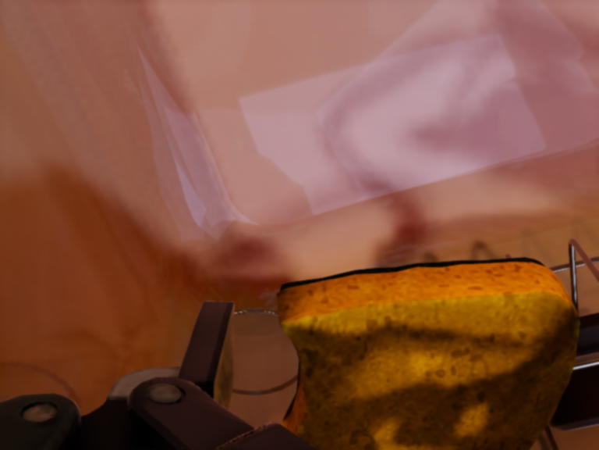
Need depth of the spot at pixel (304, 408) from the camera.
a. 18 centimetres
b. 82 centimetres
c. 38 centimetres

a.

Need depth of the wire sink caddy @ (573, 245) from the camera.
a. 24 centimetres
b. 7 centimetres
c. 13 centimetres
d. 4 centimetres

a.

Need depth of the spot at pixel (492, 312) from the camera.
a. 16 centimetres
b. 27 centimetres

a.

